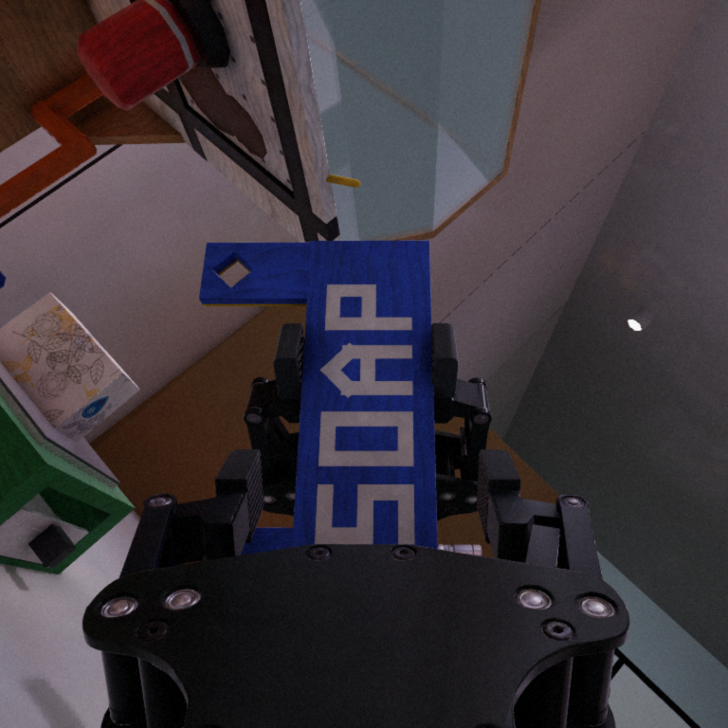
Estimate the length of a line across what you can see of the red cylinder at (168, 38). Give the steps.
Real size ≈ 6.3 cm
Edge pixels: (88, 74), (217, 17)
Size in the image = √((217 − 88)² + (74 − 17)²) = 141 px
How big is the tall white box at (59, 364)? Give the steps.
Real size ≈ 10.5 cm
Edge pixels: (18, 314), (105, 418)
Size in the image = √((105 − 18)² + (418 − 314)²) = 136 px
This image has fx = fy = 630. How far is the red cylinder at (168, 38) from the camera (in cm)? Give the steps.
Depth = focal length × real size / size in the image = 630 × 6.3 / 141 = 28.1 cm
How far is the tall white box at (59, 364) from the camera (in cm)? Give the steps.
Depth = focal length × real size / size in the image = 630 × 10.5 / 136 = 48.6 cm
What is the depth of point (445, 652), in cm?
9.5
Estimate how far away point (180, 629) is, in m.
0.100
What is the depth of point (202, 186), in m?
0.820
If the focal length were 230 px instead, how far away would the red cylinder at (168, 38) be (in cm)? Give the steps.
Depth = focal length × real size / size in the image = 230 × 6.3 / 141 = 10.3 cm
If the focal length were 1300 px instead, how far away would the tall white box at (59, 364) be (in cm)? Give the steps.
Depth = focal length × real size / size in the image = 1300 × 10.5 / 136 = 100.4 cm
